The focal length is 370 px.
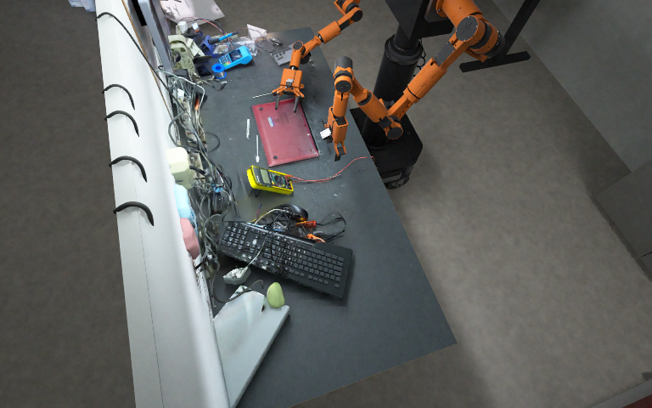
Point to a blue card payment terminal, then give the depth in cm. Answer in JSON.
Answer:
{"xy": [244, 52], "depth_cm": 180.1}

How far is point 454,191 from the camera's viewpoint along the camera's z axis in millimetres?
2490

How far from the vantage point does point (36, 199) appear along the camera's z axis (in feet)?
7.263

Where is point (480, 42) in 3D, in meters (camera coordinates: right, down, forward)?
(0.461, -0.481, 1.113)

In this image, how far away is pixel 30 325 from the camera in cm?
189.6

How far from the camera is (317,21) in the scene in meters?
3.172

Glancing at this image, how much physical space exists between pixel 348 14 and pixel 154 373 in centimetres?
161.8

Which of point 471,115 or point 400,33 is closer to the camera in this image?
point 400,33

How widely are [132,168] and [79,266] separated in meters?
1.692

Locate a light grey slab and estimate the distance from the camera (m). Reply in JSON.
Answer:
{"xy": [235, 328], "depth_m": 1.204}

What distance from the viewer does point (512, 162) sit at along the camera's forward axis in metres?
2.645

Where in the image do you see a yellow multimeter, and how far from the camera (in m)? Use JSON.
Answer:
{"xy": [264, 179], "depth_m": 1.415}

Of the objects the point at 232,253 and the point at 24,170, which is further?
the point at 24,170

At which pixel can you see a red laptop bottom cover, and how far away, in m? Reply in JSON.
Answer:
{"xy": [280, 133], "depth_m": 1.648}

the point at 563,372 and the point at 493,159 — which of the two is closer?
the point at 563,372

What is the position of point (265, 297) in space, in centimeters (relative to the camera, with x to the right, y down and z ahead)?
(-20.4, 31.6, 125.7)

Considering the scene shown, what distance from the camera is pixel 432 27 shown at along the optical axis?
4.477 ft

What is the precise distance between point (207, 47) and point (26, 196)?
4.772 ft

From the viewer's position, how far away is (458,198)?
97.16 inches

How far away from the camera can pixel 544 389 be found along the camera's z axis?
1962mm

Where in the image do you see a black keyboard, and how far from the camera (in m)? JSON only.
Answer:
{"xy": [319, 259], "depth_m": 1.346}

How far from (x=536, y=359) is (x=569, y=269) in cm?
62.6
